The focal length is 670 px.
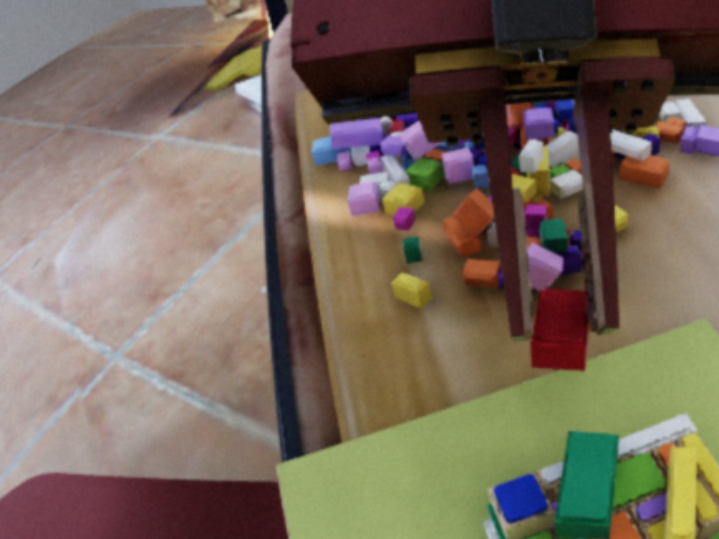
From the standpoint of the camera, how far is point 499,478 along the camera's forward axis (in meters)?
0.225

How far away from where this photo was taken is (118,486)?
0.589m

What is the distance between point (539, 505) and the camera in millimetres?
183

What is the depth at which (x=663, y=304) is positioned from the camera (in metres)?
0.272

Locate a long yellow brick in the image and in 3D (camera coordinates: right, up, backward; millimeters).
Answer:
(680, 516), at (85, -67, -156)

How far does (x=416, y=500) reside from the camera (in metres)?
0.227

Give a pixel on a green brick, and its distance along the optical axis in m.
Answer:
[597, 476], 0.173 m

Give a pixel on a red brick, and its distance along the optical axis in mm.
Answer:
(550, 335), 180 mm

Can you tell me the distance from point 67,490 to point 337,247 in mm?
435

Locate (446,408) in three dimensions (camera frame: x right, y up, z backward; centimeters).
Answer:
(3.4, -5.5, -26.0)

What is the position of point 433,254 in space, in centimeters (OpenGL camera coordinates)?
(3.7, 0.8, -33.6)

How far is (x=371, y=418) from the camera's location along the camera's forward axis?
0.871 feet

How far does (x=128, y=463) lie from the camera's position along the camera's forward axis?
0.931 metres

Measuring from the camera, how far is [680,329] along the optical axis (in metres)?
0.254

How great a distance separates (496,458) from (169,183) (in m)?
1.461
